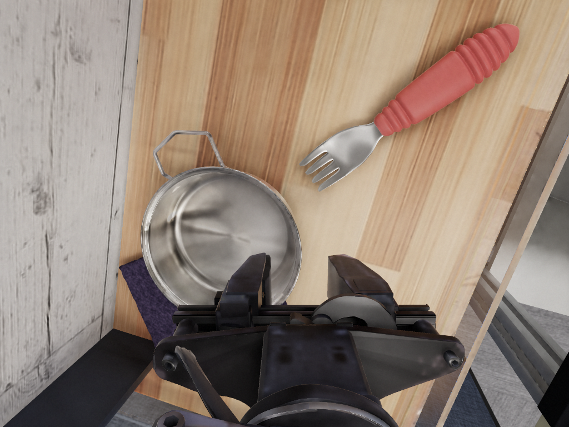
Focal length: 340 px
In this image, which is closer: the fork at (x=495, y=49) or pixel (x=263, y=288)? Tell me briefly.

The nearer one is pixel (x=263, y=288).

What is the depth value of pixel (x=339, y=334)? Tell me briefly.

10.6 centimeters or so.

how far away is the silver metal pot at (x=179, y=248) from the camera in this shot
Tell me briefly.

I'd say 24.5 centimeters.

For this image, determine the depth of pixel (x=381, y=326). Tell me briefly.

Its depth is about 12.0 centimeters.

How much distance separates the camera from pixel (x=162, y=315)? Tell me briefly.

Somewhere near 26.6 centimeters.

How far away from the viewer does pixel (x=161, y=348) sit? Tell me briefly.

Roughly 11.1 centimeters from the viewpoint.

Compared with pixel (x=559, y=268), is pixel (x=253, y=376) closer to the camera?

Yes.

